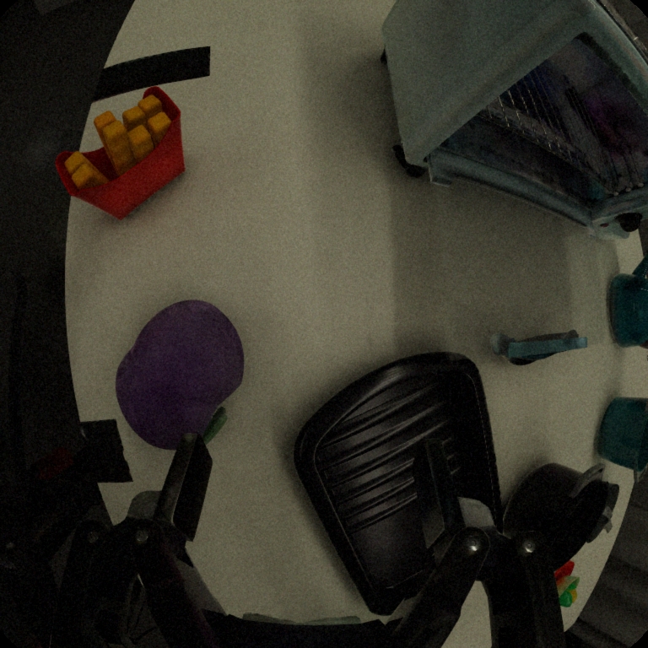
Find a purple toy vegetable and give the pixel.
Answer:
[163,377]

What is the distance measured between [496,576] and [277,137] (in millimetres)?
283

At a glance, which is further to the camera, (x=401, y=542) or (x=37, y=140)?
(x=37, y=140)

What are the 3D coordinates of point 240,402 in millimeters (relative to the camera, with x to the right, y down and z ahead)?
(-57, 54, 199)

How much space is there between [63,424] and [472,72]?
130.7 centimetres

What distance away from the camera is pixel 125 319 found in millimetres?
181

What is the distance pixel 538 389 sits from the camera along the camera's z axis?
271 mm

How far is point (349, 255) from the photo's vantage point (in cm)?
22.1

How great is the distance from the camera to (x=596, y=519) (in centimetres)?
20.3

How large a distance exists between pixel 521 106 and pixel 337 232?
0.874 ft

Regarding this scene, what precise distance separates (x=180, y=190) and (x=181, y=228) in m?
0.030

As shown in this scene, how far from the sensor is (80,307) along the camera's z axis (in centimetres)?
17.2

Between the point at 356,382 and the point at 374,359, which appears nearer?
the point at 356,382

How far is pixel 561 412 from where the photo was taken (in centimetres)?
28.4

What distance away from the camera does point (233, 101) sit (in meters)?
0.201

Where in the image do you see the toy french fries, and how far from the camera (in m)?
(109,202), 0.145 m

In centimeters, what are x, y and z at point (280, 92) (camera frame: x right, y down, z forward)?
(-3.7, -20.0, 21.1)

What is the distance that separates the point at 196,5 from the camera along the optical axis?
18.9 centimetres
